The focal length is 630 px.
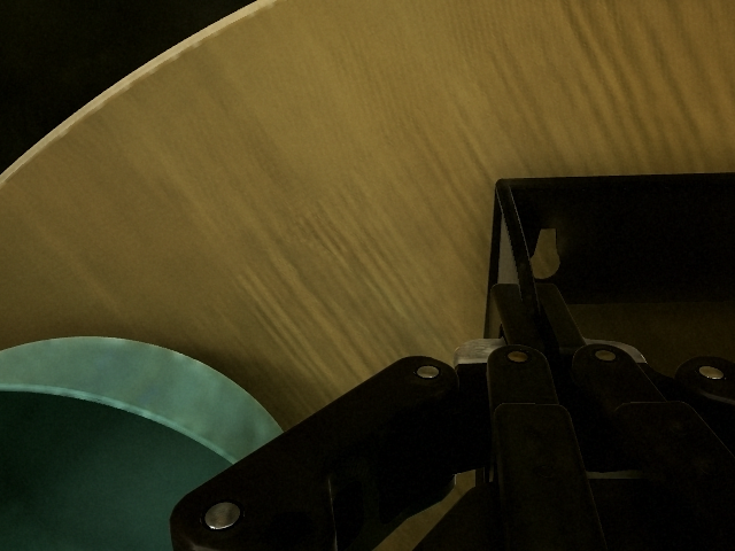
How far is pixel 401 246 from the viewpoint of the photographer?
0.735 ft

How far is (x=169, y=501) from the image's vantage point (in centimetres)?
26.1

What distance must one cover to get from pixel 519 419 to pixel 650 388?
3.1 cm

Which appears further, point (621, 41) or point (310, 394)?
point (310, 394)

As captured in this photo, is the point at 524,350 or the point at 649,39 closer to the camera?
the point at 524,350

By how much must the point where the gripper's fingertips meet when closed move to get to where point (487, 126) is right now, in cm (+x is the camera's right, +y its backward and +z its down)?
(-0.2, -3.7, -6.0)

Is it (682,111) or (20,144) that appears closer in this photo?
(682,111)

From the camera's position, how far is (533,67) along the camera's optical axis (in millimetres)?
199

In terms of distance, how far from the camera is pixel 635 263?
19.5 centimetres

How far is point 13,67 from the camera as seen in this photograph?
2.997 feet

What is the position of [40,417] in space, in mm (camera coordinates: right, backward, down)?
(-125, -244, 54)

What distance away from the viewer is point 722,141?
0.679 feet

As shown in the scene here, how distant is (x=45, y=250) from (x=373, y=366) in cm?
12.6

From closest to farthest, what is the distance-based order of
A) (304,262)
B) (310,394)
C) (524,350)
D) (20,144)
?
(524,350) < (304,262) < (310,394) < (20,144)

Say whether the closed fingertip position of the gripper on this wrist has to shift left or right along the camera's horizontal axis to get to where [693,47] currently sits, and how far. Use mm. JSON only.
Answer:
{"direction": "right", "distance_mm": 62}

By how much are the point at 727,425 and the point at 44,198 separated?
0.214 m

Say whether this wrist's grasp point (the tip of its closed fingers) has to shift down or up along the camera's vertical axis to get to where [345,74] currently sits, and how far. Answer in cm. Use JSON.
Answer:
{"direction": "up", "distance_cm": 7.5}

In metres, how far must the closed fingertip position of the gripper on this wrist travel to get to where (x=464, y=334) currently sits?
0.070

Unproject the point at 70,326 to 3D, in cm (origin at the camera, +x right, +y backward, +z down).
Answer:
(-11.1, -23.9, 1.9)

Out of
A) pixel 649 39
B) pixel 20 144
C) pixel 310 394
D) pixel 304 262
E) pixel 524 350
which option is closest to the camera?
pixel 524 350

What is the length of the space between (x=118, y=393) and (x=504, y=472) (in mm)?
123

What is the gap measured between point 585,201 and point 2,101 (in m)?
0.983

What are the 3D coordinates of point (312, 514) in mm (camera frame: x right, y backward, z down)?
(-7, -86, 33)

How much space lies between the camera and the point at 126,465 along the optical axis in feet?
0.835

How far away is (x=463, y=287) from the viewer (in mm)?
230

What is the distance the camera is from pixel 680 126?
8.08 inches

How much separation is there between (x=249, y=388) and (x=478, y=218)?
4.38 inches
